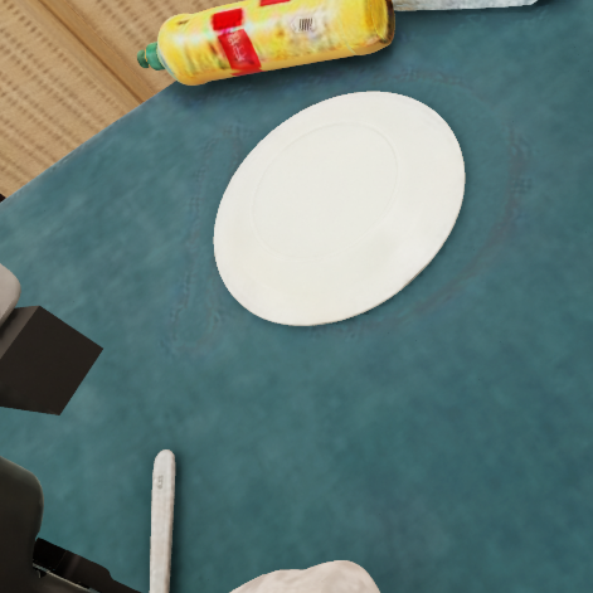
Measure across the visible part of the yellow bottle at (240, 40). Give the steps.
Physical size ≈ 21.0 cm
Edges: (158, 59), (392, 7)
Size in the image = √((392 − 158)² + (59 − 7)²) = 240 px
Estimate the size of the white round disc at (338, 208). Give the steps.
Physical size ≈ 20.4 cm
Edges: (241, 305), (435, 112)
Size in the image = √((435 − 241)² + (305 − 112)²) = 274 px
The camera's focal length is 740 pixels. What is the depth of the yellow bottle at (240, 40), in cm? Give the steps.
Depth = focal length × physical size / size in the image = 740 × 21.0 / 240 = 64.8 cm
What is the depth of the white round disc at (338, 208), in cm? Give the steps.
Depth = focal length × physical size / size in the image = 740 × 20.4 / 274 = 55.1 cm
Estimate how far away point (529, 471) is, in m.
0.414
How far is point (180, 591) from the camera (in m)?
0.458
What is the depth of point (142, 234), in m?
0.622
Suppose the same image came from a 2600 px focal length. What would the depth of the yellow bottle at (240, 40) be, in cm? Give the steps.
Depth = focal length × physical size / size in the image = 2600 × 21.0 / 240 = 227.5 cm
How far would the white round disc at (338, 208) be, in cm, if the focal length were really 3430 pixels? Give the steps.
Depth = focal length × physical size / size in the image = 3430 × 20.4 / 274 = 255.4 cm
